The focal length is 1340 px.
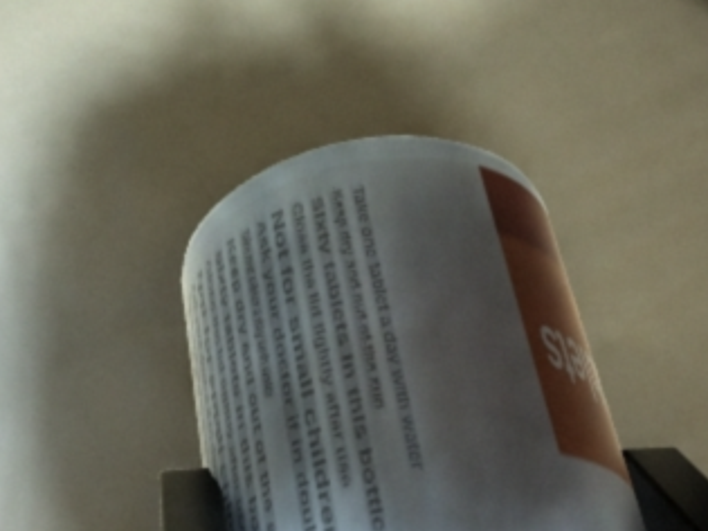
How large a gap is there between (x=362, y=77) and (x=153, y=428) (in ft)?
0.270

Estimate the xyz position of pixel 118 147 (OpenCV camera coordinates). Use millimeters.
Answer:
(-43, -22, 244)

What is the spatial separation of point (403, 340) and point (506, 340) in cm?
1.2

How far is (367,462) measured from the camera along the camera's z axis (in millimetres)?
143

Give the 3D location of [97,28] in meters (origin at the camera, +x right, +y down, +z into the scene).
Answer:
(-0.050, -0.046, 0.258)

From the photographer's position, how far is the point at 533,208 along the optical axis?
174 mm

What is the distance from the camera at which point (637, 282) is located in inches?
9.50

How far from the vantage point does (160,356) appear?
22.3 cm

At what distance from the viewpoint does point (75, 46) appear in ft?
0.837

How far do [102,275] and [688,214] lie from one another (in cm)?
10.5

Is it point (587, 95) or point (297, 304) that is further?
point (587, 95)

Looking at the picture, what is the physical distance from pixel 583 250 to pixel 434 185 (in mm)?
85

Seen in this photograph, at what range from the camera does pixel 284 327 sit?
0.156m

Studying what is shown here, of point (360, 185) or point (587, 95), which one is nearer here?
point (360, 185)

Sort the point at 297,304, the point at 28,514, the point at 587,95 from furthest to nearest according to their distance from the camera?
the point at 587,95
the point at 28,514
the point at 297,304

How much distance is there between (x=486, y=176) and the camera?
16.9 centimetres

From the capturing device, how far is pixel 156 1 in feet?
0.862

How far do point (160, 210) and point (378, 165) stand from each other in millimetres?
82

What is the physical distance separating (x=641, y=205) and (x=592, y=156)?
0.51 inches

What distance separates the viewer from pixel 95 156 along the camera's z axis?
0.243 metres

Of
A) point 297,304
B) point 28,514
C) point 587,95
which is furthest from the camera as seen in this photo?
point 587,95

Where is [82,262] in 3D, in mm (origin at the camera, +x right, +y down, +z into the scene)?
(-47, -1, 231)
